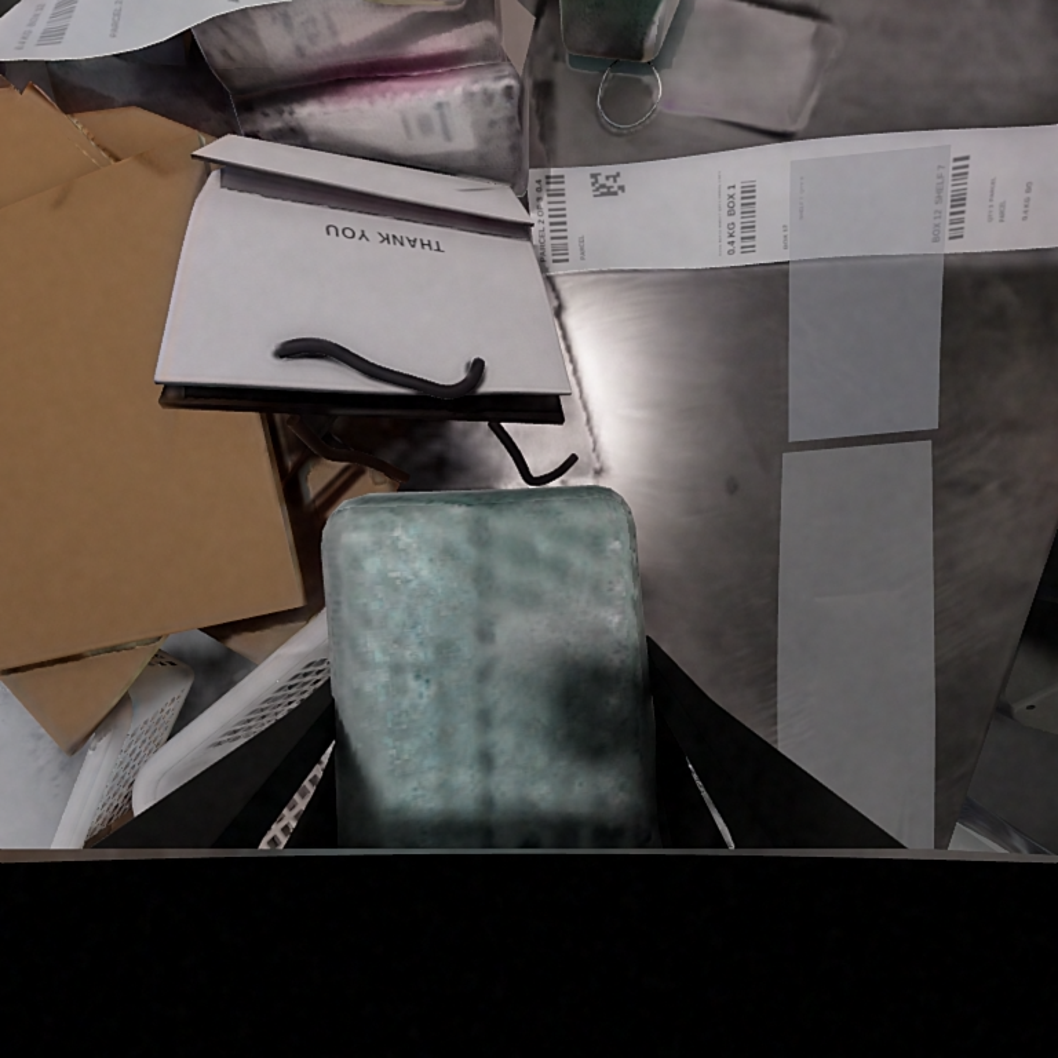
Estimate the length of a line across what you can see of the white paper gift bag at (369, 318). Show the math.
Real span ≈ 16.9 cm
Endpoints: (175, 282), (563, 354)
Apparent span = √((563 − 175)² + (354 − 282)²) = 395 px
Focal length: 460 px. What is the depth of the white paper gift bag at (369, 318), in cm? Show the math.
Depth = focal length × real span / apparent span = 460 × 16.9 / 395 = 19.7 cm
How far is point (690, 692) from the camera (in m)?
0.10
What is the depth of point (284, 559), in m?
0.24
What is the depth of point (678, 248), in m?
0.33
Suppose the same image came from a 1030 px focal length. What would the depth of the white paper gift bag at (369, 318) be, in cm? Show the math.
Depth = focal length × real span / apparent span = 1030 × 16.9 / 395 = 44.1 cm
